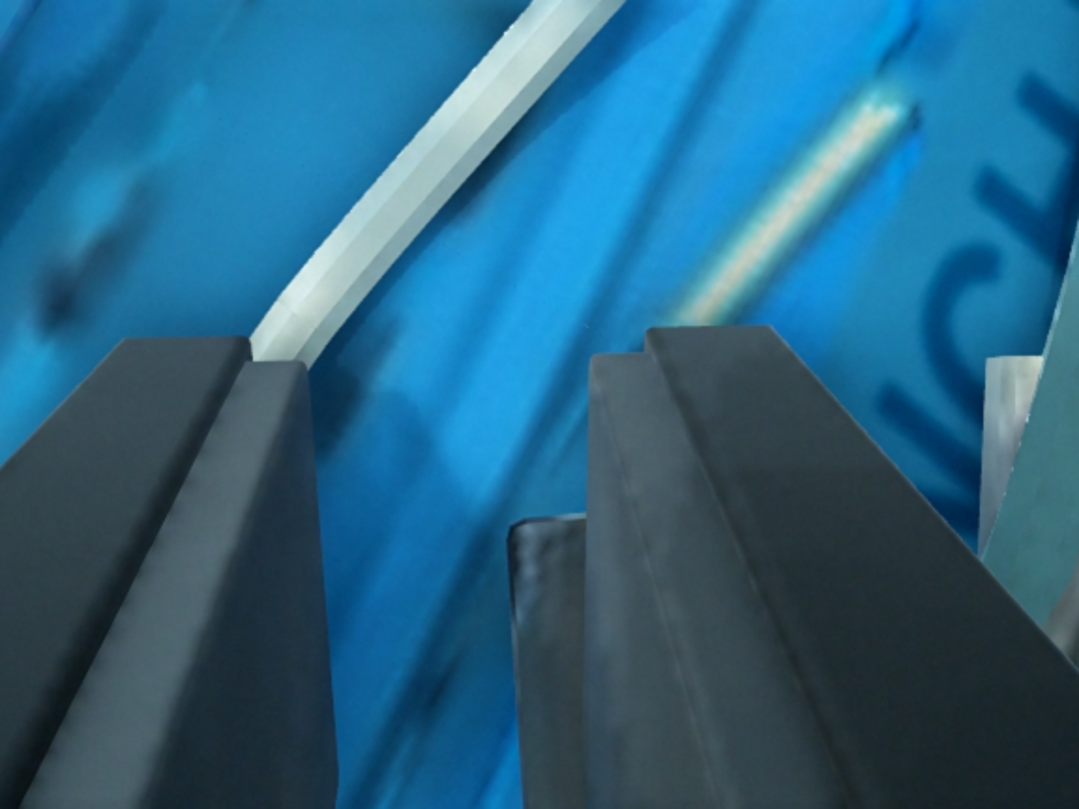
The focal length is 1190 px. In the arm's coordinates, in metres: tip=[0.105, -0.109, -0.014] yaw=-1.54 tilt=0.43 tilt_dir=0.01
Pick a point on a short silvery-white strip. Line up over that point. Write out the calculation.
Short silvery-white strip: at (1012, 388)
Going straight down, the gripper lands at: (456, 567)
Error right in the picture: about 0.033 m
Error up in the picture: about 0.010 m
Picture right, in the arm's axes = (cos(yaw), sin(yaw)) = (cos(-1.54), sin(-1.54)) = (0.031, -1.000)
Picture up, in the arm's axes = (-sin(yaw), cos(yaw)) = (1.000, 0.031)
Move = error right * picture right + error up * picture up = 0.033 * (0.031, -1.000) + 0.010 * (1.000, 0.031) = (0.011, -0.033) m
Target = tip + move = (0.105, -0.109) + (0.011, -0.033) = (0.116, -0.142) m
Length of the move = sqrt(0.011^2 + (-0.033)^2) = 0.035 m
Lined up before the move (within 0.02 m)? 0.035 >= 0.02, so no
